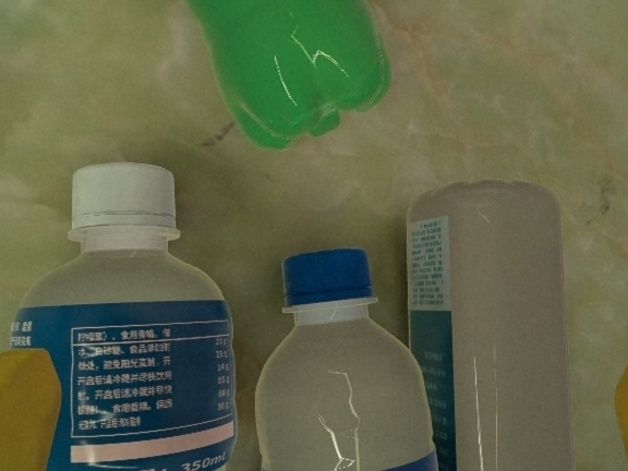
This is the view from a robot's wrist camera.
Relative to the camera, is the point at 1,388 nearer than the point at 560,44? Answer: yes
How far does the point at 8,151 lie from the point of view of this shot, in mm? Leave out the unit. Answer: 220
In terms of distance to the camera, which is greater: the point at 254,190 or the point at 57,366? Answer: point at 254,190
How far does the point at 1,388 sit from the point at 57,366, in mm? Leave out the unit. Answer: 78
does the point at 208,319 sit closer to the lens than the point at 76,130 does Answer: yes
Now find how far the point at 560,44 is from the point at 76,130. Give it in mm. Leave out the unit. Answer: 234
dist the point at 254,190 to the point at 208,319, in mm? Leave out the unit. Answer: 82
